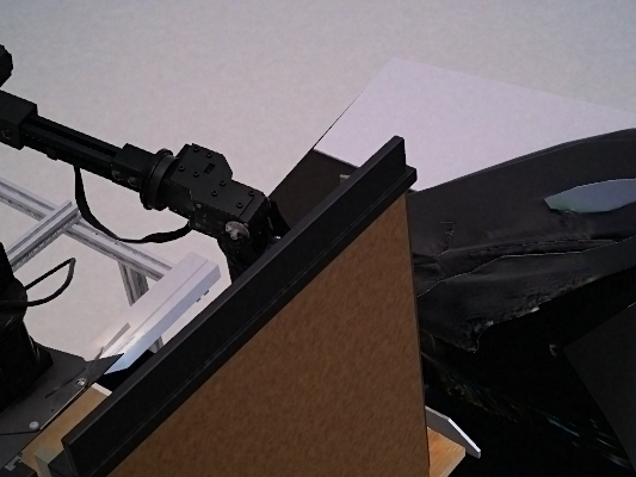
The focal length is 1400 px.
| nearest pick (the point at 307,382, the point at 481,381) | The point at 307,382 |
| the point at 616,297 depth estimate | 1.5 meters |
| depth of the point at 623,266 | 1.5 meters |
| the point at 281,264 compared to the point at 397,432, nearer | The point at 281,264 |
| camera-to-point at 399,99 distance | 1.8 meters |
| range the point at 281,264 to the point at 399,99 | 0.9 meters |
